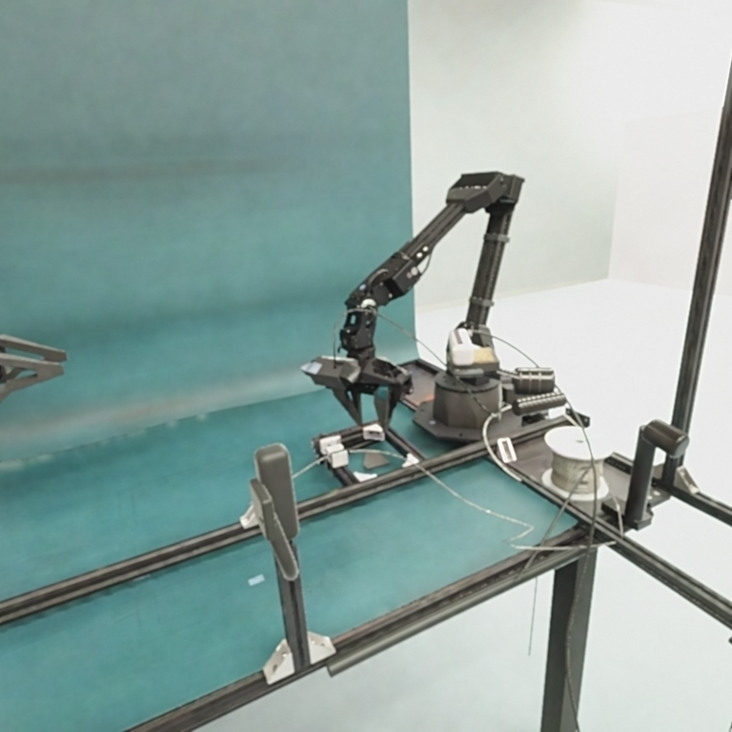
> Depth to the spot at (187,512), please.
0.792 m.
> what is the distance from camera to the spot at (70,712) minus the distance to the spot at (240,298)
-0.658 m.
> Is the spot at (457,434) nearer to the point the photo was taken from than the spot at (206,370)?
Yes.
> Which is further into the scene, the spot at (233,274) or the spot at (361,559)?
The spot at (233,274).
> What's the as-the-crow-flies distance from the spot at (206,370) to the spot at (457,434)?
0.601 m.
